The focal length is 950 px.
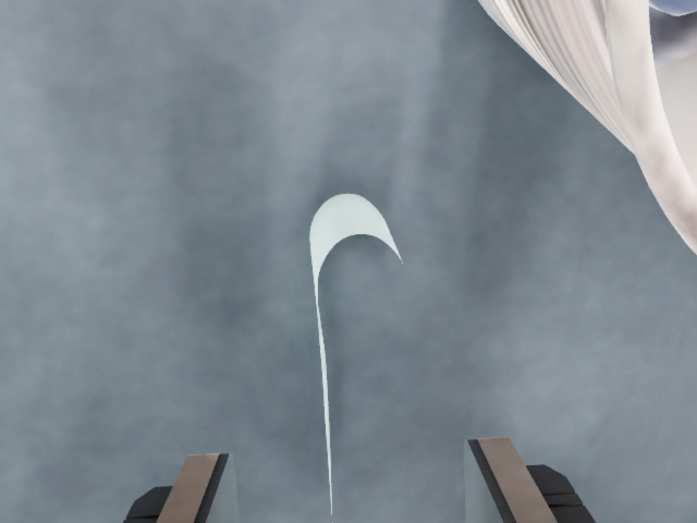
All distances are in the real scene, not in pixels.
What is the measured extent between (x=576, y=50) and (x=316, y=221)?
72 millimetres

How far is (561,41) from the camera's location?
99 mm

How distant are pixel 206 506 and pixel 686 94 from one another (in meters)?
0.093

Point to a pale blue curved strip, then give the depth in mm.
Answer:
(344, 218), 150 mm

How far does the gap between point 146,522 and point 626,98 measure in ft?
0.306

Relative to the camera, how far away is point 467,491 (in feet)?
0.496

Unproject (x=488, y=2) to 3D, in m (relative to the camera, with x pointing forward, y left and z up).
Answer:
(0.139, -0.020, 0.038)

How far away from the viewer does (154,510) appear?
0.139 meters

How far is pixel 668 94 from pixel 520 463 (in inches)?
2.38

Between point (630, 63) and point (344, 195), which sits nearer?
point (630, 63)

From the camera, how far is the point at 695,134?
0.429 feet

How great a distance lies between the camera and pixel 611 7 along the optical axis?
71 mm

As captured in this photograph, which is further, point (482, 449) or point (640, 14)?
point (482, 449)

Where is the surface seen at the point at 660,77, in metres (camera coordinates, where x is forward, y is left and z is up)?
(0.152, -0.050, 0.029)

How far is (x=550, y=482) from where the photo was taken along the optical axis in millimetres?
141

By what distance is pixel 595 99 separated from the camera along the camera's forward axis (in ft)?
0.319

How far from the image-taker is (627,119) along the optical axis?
0.244ft

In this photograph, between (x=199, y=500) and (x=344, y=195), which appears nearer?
(x=199, y=500)
